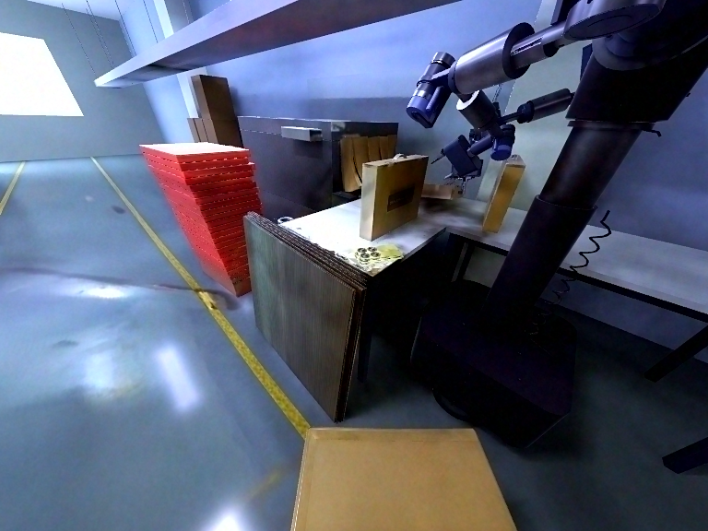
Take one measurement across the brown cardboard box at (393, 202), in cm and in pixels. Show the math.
Physical size ≈ 32.0 cm
Edge pixels: (392, 230), (395, 156)
Size in the image = √((395 - 392)² + (230 - 156)²) = 74 px
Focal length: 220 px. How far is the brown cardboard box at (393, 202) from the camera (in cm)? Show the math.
Depth = focal length × physical size / size in the image = 220 × 32.0 / 74 = 95.1 cm
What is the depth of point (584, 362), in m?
1.344
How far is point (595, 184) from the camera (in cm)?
61.8
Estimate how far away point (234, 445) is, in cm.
95.5
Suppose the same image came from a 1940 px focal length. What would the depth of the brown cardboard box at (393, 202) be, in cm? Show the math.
Depth = focal length × physical size / size in the image = 1940 × 32.0 / 74 = 838.9 cm
